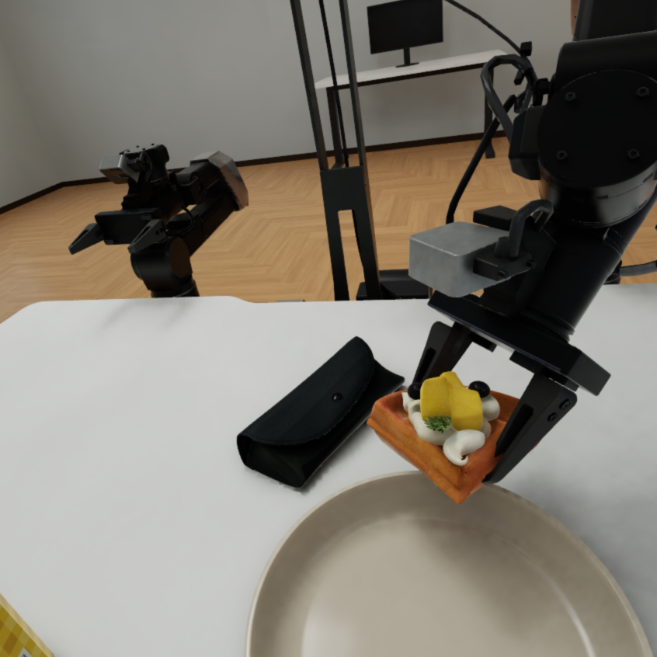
| the black folded pouch at pixel (349, 390) z distance from camera | 17.5 in |
| more remote of the triangular pastry at pixel (471, 425) and the spot at pixel (291, 345) | The spot at pixel (291, 345) |
| nearer of the spot at pixel (499, 638) and the spot at pixel (391, 459) | The spot at pixel (499, 638) |
| the spot at pixel (265, 502) observed depth | 15.5 in |
| the spot at pixel (319, 599) distance from lens | 12.4 in |
| the spot at pixel (511, 314) depth (from camera) | 11.1 in |
